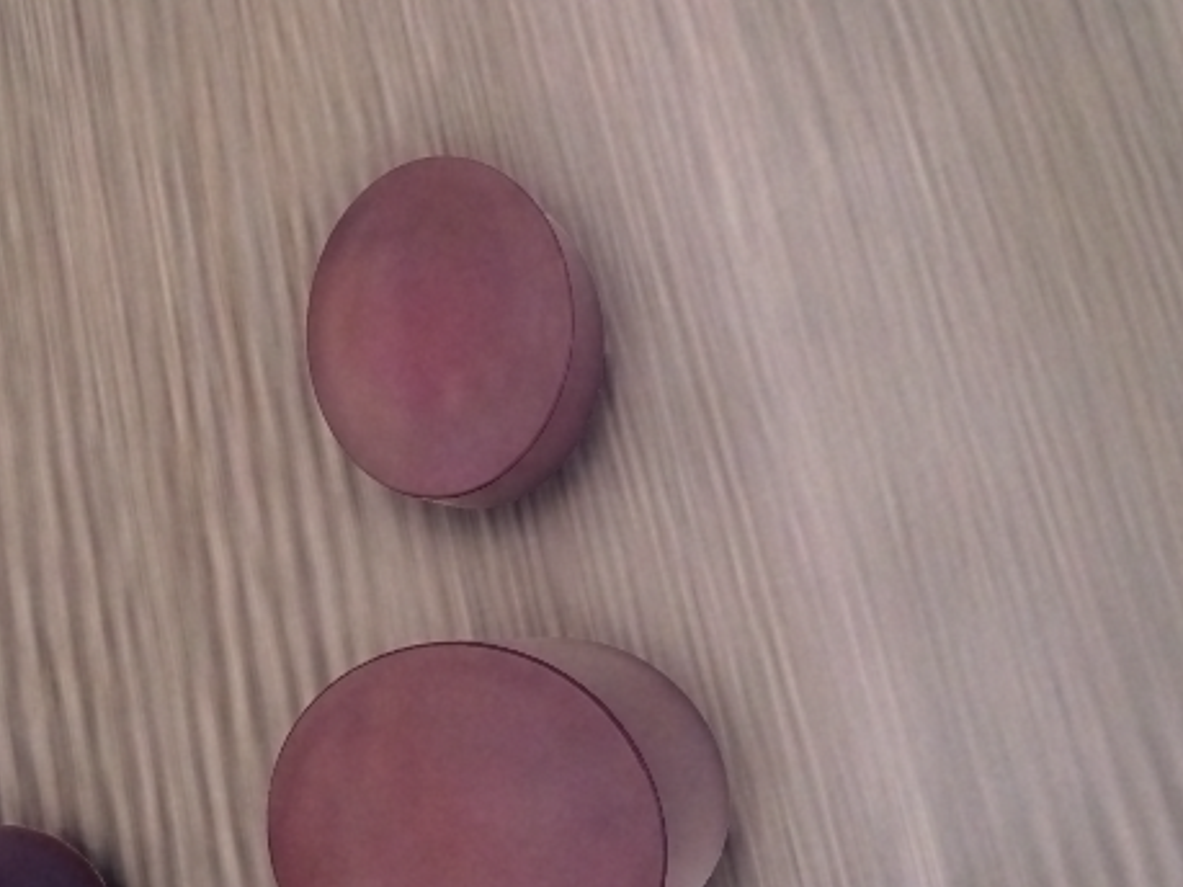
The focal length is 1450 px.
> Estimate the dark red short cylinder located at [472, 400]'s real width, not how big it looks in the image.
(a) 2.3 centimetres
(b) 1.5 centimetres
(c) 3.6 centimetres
(c)
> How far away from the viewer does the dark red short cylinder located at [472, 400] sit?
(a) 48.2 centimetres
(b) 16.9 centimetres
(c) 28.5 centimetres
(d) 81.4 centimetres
(b)
